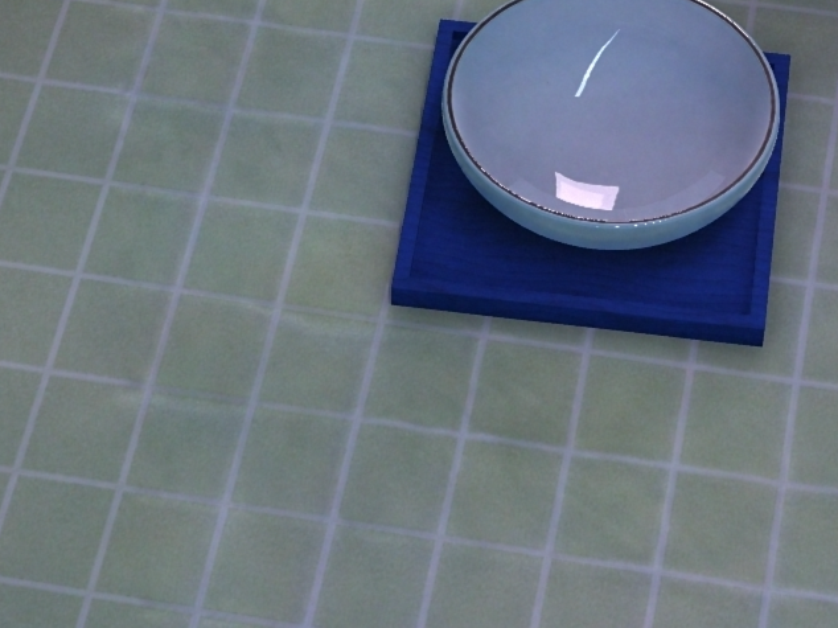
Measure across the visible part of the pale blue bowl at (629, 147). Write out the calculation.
Actual span ≈ 12.7 cm
Opposite edges: (442, 114), (779, 114)
Apparent span = 779 - 442 = 337 px
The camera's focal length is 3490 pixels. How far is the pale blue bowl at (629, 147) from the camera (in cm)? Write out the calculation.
Depth = focal length · actual span / apparent span = 3490 · 12.7 / 337 = 131.5 cm
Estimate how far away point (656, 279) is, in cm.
131.8
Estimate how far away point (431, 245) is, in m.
1.33
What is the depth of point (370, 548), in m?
1.25
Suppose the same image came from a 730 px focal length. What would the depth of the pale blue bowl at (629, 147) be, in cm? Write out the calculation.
Depth = focal length · actual span / apparent span = 730 · 12.7 / 337 = 27.5 cm
